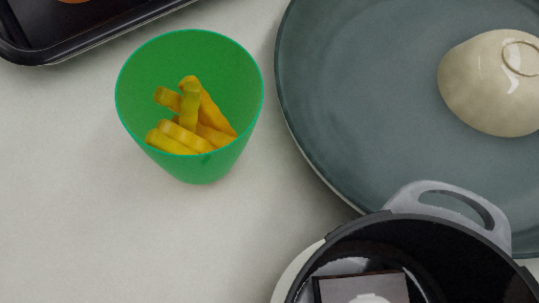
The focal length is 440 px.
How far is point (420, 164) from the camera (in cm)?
29.0
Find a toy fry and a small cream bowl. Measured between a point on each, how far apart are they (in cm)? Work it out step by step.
Toy fry: pixel (166, 95), depth ~ 26.4 cm
Small cream bowl: pixel (501, 86), depth ~ 28.0 cm
Offset in the image plane ~ 21.2 cm
Depth offset = 28.0 - 26.4 = 1.6 cm
Distance = sqrt(offset in the image plane**2 + depth offset**2) = sqrt(21.2**2 + 1.6**2) = 21.3 cm
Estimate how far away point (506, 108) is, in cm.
28.3
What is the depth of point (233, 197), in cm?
28.7
